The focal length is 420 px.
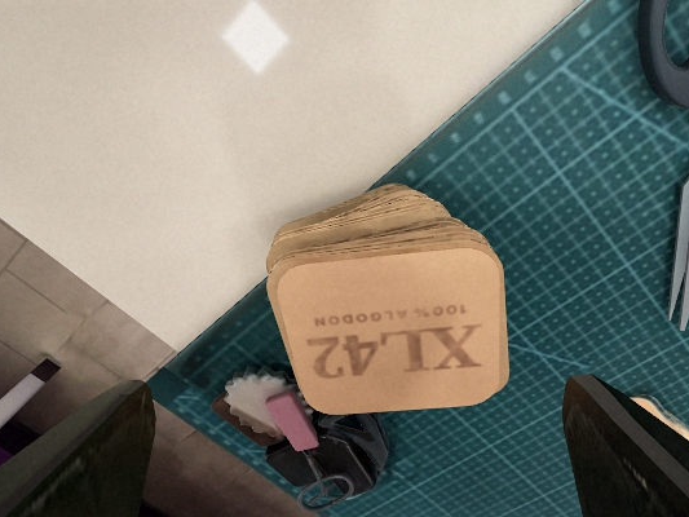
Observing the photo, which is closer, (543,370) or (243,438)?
(543,370)

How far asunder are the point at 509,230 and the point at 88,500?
0.484 feet

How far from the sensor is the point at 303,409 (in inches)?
7.61

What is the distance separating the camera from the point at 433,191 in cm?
15.5

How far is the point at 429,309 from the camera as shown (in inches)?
4.42

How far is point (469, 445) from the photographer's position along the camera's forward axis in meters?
0.21

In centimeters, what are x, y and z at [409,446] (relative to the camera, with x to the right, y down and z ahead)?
(3.4, 9.8, 21.4)

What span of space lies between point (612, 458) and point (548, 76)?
0.393 ft

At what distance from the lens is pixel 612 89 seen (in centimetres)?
13.5

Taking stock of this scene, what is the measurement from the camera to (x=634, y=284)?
0.16 metres

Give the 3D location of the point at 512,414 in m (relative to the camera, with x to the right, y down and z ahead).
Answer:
(0.082, 0.076, 0.199)

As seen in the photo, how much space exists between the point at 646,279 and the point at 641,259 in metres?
0.01

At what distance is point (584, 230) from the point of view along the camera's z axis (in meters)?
0.16

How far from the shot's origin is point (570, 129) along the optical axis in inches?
5.56

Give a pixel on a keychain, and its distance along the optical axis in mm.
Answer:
[266, 405], 189 mm

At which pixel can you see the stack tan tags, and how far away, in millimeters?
(330, 310), 115 millimeters

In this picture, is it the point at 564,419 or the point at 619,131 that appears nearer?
the point at 564,419

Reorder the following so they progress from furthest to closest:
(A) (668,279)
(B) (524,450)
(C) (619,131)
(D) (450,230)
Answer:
1. (B) (524,450)
2. (A) (668,279)
3. (C) (619,131)
4. (D) (450,230)

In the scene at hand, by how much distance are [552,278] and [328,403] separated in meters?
0.10
